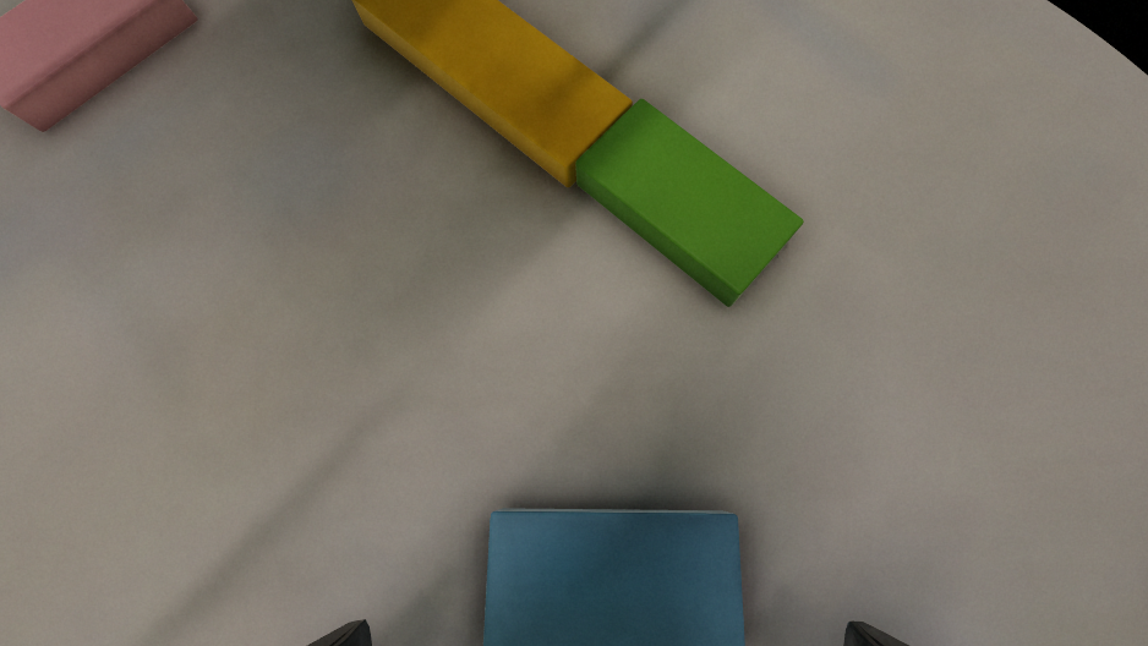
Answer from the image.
Question: How long is the green block seen at (682,222) (metres)?
Answer: 0.06 m.

Question: Does the green block seen at (682,222) measure less than 0.048 m from side to side? Answer yes or no.
Answer: Yes.

Question: Which sits further from the lens, the light blue block seen at (670,559) or the green block seen at (682,222)?
Answer: The green block.

Question: Depth of the orange block seen at (523,71) from the viewer (metres)?
Answer: 0.16 m.

